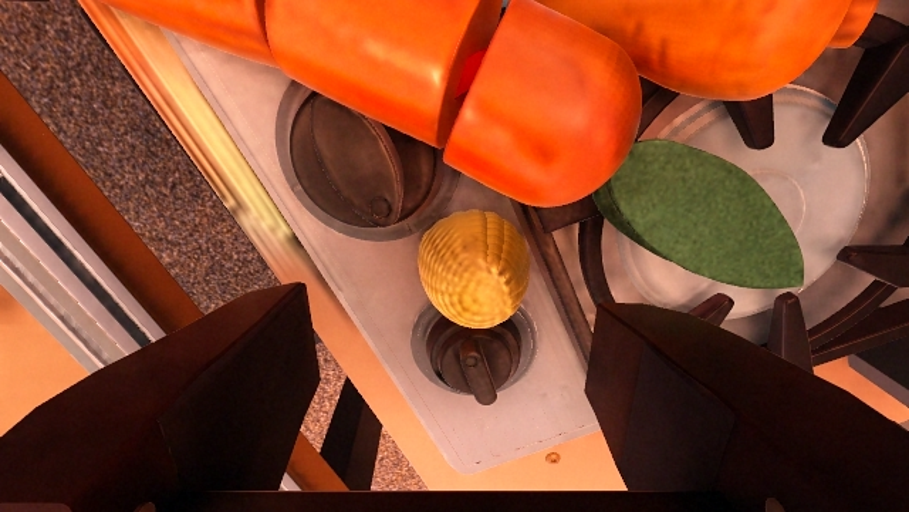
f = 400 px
When the large orange carrot at (543, 105) and the yellow corn are compared by camera distance, the farther is the yellow corn.
Edge to edge, the yellow corn spans 3.3 cm.
The real-world distance between the yellow corn at (477, 279) and the large orange carrot at (543, 105) is approximately 4.8 cm.
